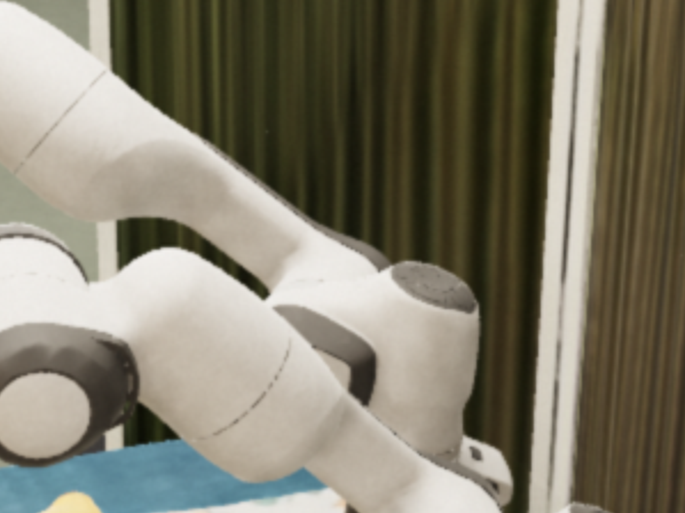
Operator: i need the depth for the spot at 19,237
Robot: roughly 3.16 metres
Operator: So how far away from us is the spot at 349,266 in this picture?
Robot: roughly 3.55 metres
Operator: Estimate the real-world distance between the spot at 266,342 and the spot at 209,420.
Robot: roughly 0.07 metres
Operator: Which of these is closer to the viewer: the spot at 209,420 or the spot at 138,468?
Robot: the spot at 209,420
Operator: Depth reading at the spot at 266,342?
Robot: roughly 3.12 metres
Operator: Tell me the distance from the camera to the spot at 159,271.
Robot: roughly 3.10 metres
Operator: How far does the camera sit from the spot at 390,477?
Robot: roughly 3.31 metres
